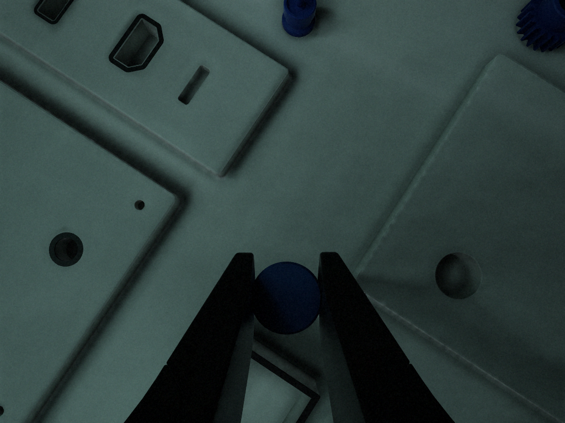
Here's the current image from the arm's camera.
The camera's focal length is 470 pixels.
camera to the blue peg located at (275, 287) distance pls
Report lengths in m. Just the number.
=> 0.101
Would you say the spot at (69, 394) sits under 0.28 meters away from the camera? Reply YES or NO.
=> YES
I need to know which of the spot at (59, 353) and the spot at (443, 421) is farther from the camera.
=> spot at (59, 353)
distance camera the spot at (199, 280)
Report lengths in m. Just the number.
=> 0.183
I'd like the distance from the camera to the spot at (399, 298). Report lengths in m. Just the number.
=> 0.169
Report the depth value at the spot at (508, 222). Report lengths in m. Just the number.
=> 0.172
I'd like the distance from the camera to the spot at (146, 104). Report lengths in m. Just the number.
=> 0.180
How far is it from the spot at (69, 394) over to the blue peg located at (275, 287)? Report lengths in m. Just the number.
=> 0.124
